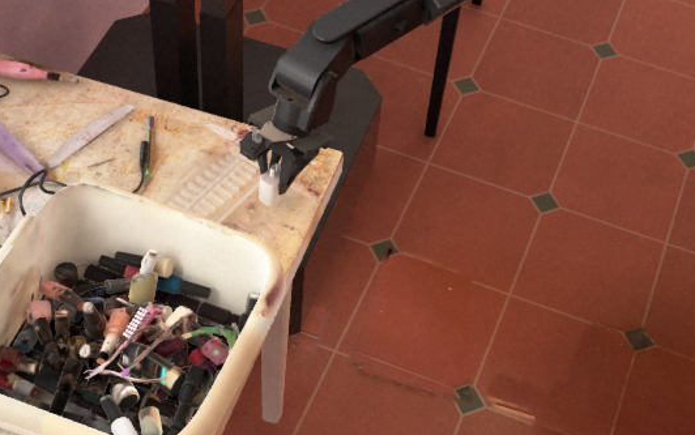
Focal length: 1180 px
the white nail polish bottle seen at (127, 433) distance from viewpoint: 1.4 m
the spot at (339, 55) z distance from camera: 1.5 m
the yellow-green bottle seen at (146, 277) distance to camera: 1.5 m
depth at the spot at (258, 311): 1.4 m
